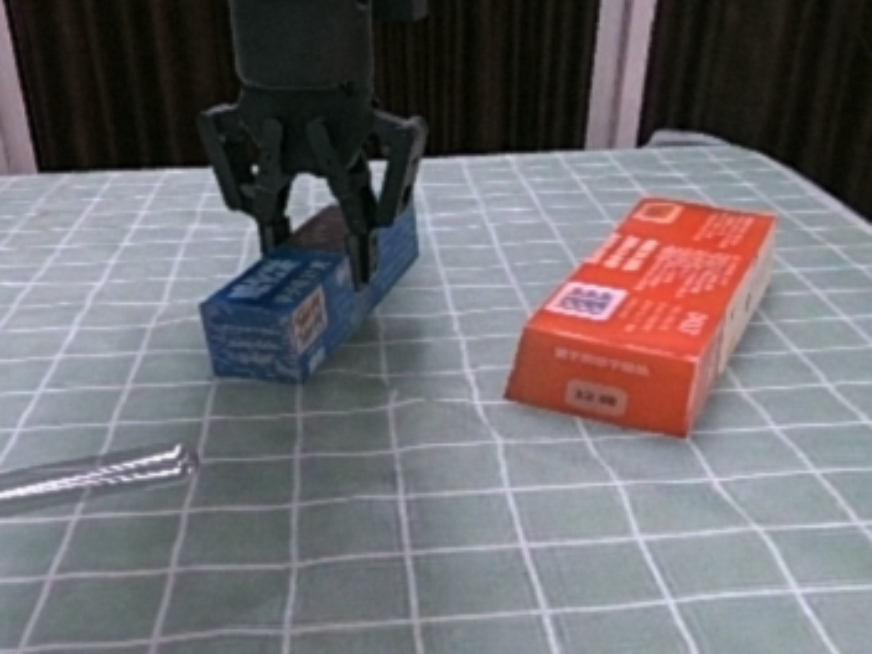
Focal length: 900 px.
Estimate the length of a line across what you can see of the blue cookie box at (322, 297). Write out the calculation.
Physical span ≈ 6.9 cm
Edges: (282, 245), (351, 333)
Span in the image = √((351 − 282)² + (333 − 245)²) = 112 px
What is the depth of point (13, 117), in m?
1.001
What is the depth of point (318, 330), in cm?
50.2
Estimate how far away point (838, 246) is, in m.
0.650
